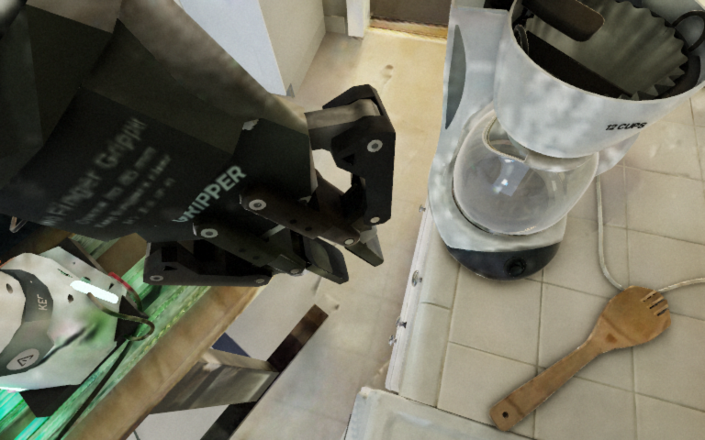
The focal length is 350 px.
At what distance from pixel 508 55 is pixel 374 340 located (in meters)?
1.212

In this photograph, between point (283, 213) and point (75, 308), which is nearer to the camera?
point (283, 213)

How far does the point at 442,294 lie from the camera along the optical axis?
0.484 meters

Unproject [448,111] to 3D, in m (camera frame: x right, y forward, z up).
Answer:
(0.115, 0.419, 0.130)

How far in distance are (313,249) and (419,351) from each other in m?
0.320

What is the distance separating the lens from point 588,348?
1.438ft

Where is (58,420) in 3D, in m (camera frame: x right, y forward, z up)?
(-0.405, 0.482, -0.276)

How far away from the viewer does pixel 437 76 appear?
1.886m

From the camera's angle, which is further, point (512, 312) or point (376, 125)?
point (512, 312)

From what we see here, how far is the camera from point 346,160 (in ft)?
0.417

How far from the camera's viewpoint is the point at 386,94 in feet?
6.069

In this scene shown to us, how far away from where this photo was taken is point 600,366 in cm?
43.8

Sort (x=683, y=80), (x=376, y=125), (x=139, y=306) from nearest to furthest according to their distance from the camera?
(x=376, y=125), (x=683, y=80), (x=139, y=306)

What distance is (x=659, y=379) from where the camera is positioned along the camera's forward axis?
429mm

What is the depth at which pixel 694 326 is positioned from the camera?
45.2cm

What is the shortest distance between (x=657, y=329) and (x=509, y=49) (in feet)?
1.366

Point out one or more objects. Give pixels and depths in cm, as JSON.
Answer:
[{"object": "wooden utensil", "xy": [614, 329], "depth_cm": 44.7}]

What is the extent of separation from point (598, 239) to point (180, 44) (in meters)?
0.563
